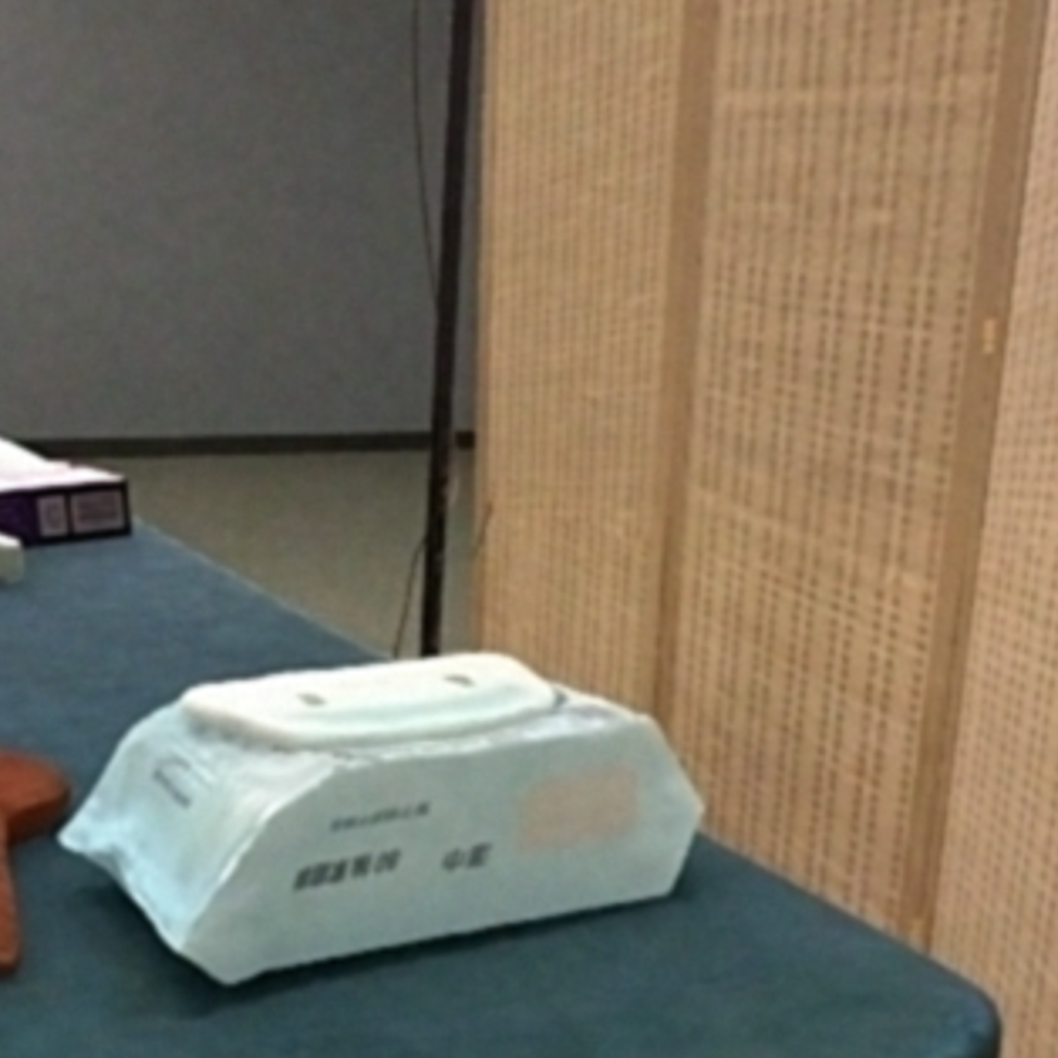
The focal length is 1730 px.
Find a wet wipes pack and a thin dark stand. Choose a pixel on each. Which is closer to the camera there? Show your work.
Wet wipes pack: pixel (315, 830), depth ≈ 49.3 cm
Thin dark stand: pixel (453, 193), depth ≈ 178.5 cm
Compare the depths: 49.3 < 178.5
Answer: wet wipes pack
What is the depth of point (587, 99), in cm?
182.8
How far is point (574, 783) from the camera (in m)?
0.542
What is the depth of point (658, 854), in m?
0.568
